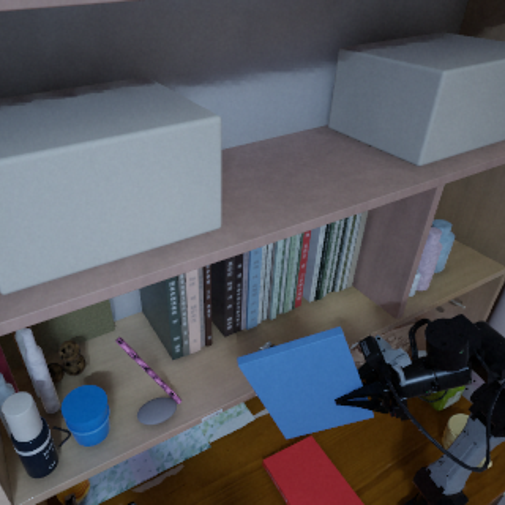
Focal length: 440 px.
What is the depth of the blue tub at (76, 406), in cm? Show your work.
True size: about 9.6 cm
Edge pixels: (86, 385), (86, 446)
Size in the image = 446 - 385 = 61 px
Depth = focal length * true size / size in the image = 440 * 9.6 / 61 = 69.2 cm
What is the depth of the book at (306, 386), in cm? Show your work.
True size: about 16.1 cm
Edge pixels: (261, 400), (358, 371)
Size in the image = sqrt((358 - 261)^2 + (400 - 371)^2) = 101 px
Depth = focal length * true size / size in the image = 440 * 16.1 / 101 = 70.1 cm
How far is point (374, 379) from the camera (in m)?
0.730
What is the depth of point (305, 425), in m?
0.778
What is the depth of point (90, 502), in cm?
110.3
